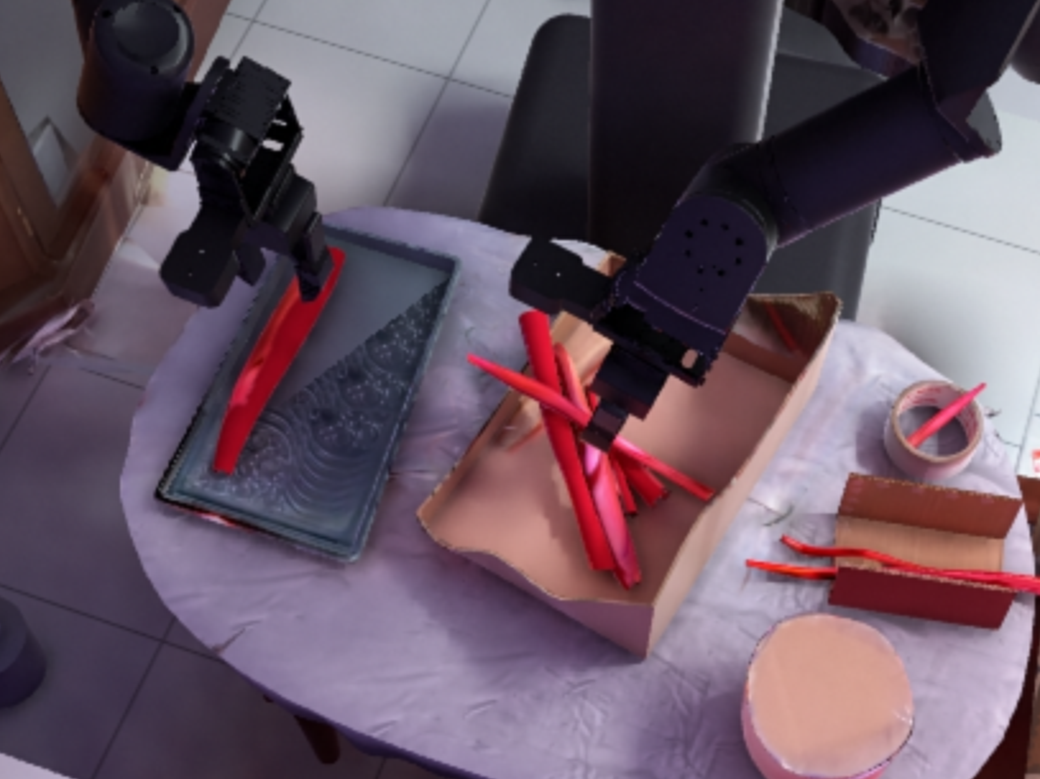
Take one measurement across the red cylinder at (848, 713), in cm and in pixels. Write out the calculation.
Actual size ≈ 13.5 cm
Edge pixels: (744, 693), (911, 726)
Size in the image = √((911 - 744)² + (726 - 693)²) = 170 px
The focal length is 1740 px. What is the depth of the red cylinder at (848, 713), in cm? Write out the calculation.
Distance from the camera = focal length · actual size / size in the image = 1740 · 13.5 / 170 = 138.2 cm
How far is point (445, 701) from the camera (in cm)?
149.9
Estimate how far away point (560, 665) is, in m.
1.52
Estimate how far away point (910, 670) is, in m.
1.53
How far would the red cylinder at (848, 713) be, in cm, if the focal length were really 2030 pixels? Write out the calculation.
Distance from the camera = focal length · actual size / size in the image = 2030 · 13.5 / 170 = 161.2 cm
